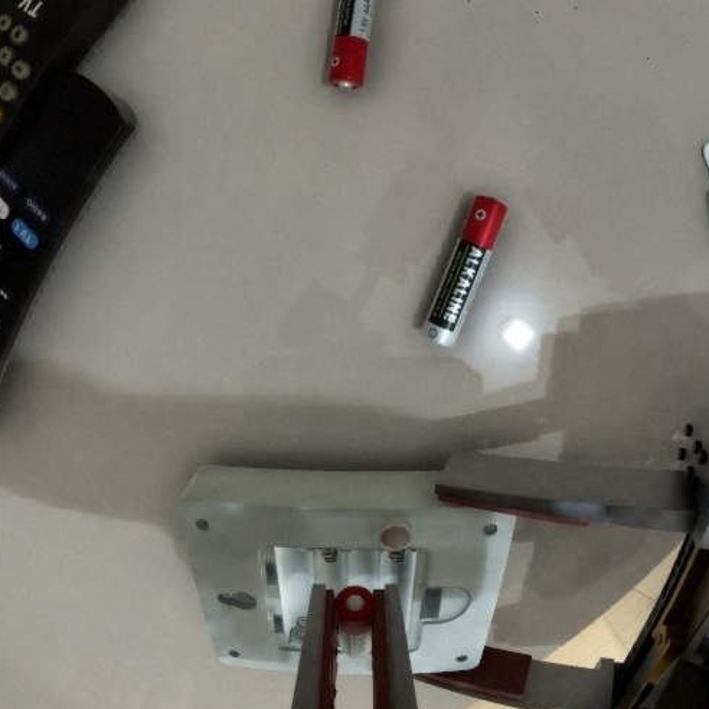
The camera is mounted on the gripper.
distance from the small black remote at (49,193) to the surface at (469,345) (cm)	13.5
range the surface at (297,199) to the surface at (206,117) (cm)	3.9
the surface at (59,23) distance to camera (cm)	9.0
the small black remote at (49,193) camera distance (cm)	10.6
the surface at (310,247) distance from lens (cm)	12.8
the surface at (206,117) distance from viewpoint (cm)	11.7
